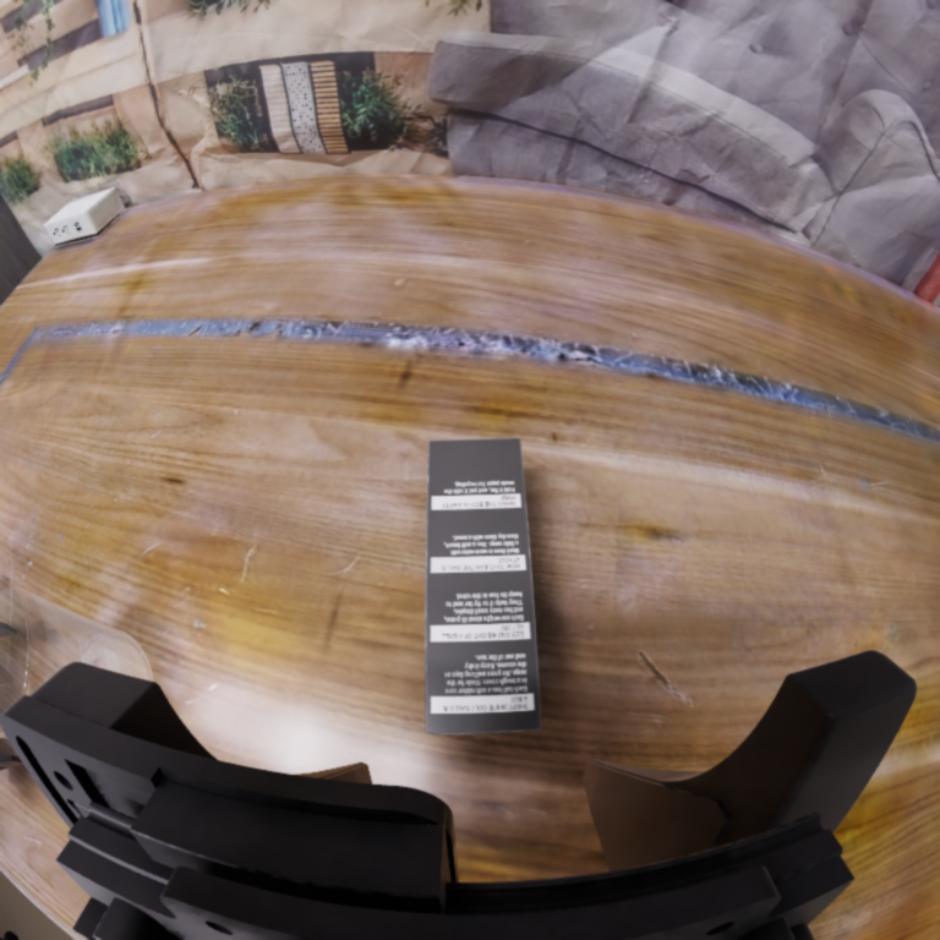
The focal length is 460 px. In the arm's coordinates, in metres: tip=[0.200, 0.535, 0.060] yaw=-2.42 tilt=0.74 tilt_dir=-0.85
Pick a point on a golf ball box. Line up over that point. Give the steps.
Golf ball box: pixel (502, 695)
Spot straight below the gripper: (477, 759)
Gap right in the picture ≈ 0.009 m
Gap up in the picture ≈ 0.029 m
Picture right, in the arm's axes = (cos(yaw), sin(yaw)) = (cos(-2.42), sin(-2.42)) = (-0.751, -0.661)
Picture up, in the arm's axes = (-sin(yaw), cos(yaw)) = (0.661, -0.751)
Move = gap right * picture right + gap up * picture up = 0.009 * (-0.751, -0.661) + 0.029 * (0.661, -0.751) = (0.012, -0.028) m
Goal = tip + move = (0.200, 0.535) + (0.012, -0.028) = (0.212, 0.507) m
Distance to move = sqrt(0.012^2 + (-0.028)^2) = 0.030 m
Lined up already (within 0.02 m)? 0.030 >= 0.02, so no
